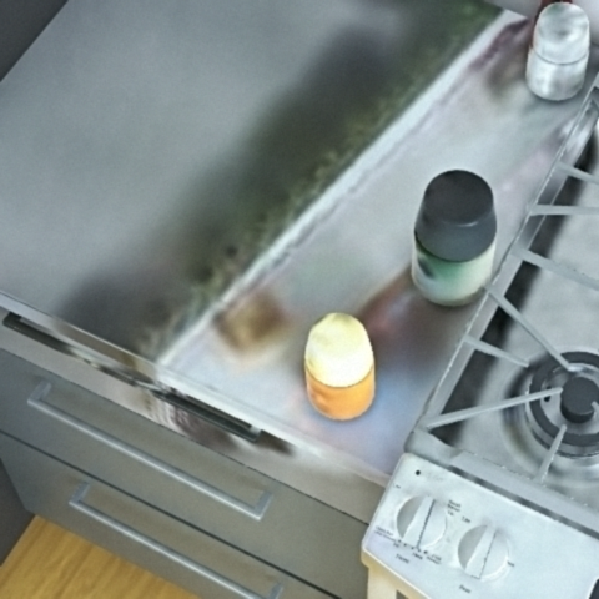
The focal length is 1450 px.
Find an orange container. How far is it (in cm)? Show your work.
Pixel: (348, 374)
Edge pixels: (304, 366), (374, 366)
Apparent size = 374 − 304 = 70 px
True size ≈ 7.2 cm
Depth = focal length × true size ÷ apparent size = 1450 × 7.2 ÷ 70 = 149.1 cm
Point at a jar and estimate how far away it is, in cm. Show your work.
Pixel: (466, 202)
Edge pixels: (414, 235), (496, 240)
Apparent size = √((496 − 414)² + (240 − 235)²) = 82 px
True size ≈ 8.8 cm
Depth = focal length × true size ÷ apparent size = 1450 × 8.8 ÷ 82 = 155.6 cm
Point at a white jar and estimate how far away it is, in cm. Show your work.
Pixel: (564, 49)
Edge pixels: (529, 46), (588, 55)
Apparent size = √((588 − 529)² + (55 − 46)²) = 60 px
True size ≈ 7.2 cm
Depth = focal length × true size ÷ apparent size = 1450 × 7.2 ÷ 60 = 174.0 cm
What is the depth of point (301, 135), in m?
1.742
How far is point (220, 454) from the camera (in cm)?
175.5
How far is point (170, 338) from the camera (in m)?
1.593
